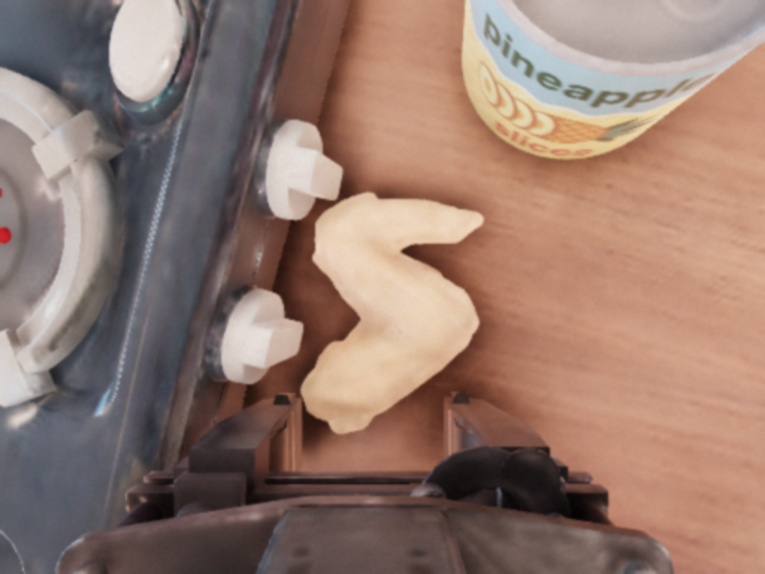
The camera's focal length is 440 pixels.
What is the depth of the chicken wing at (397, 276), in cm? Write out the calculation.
Actual size: about 6.0 cm
Edge pixels: (385, 410), (404, 199)
Size in pixels = sqrt((404 - 385)^2 + (410 - 199)^2) = 212 px
Distance from the camera = focal length * actual size / size in pixels = 440 * 6.0 / 212 = 12.5 cm
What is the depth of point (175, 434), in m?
0.11
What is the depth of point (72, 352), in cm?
11.1
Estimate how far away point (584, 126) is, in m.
0.10
